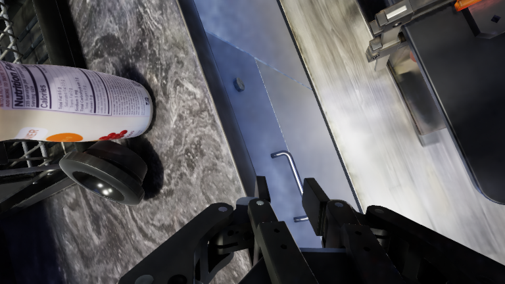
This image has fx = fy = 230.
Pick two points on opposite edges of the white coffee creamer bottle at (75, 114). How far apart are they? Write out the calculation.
Actual size ≈ 7.0 cm
Endpoints: (75, 141), (76, 67)
Apparent size = sqrt((76 - 75)^2 + (141 - 67)^2) = 74 px
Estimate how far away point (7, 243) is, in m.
0.506
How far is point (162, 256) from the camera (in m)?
0.082
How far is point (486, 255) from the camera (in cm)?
82.4
